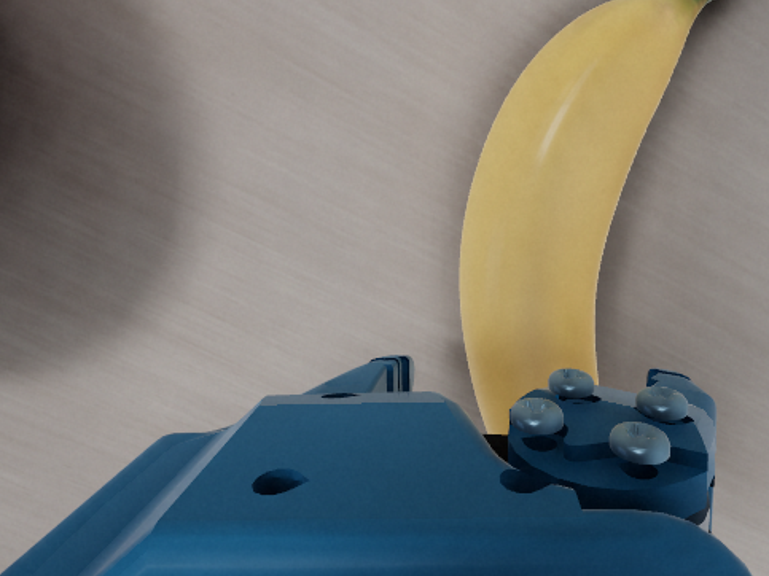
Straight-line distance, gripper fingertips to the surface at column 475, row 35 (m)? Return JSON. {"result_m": 0.080}
